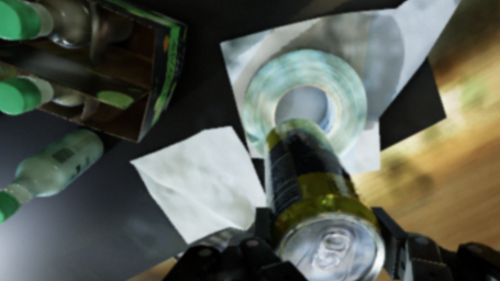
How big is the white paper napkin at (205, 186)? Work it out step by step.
Real size ~ 16.1 cm
Edge pixels: (160, 206), (253, 167)
Apparent size = sqrt((253 - 160)**2 + (206 - 167)**2) = 101 px
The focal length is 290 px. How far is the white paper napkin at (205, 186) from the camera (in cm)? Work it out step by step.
Depth = focal length * real size / apparent size = 290 * 16.1 / 101 = 46.2 cm
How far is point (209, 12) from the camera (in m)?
0.346
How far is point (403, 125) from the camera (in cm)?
42.1
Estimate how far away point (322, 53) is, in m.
0.325
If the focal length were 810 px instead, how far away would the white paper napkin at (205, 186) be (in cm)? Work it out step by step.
Depth = focal length * real size / apparent size = 810 * 16.1 / 101 = 129.1 cm
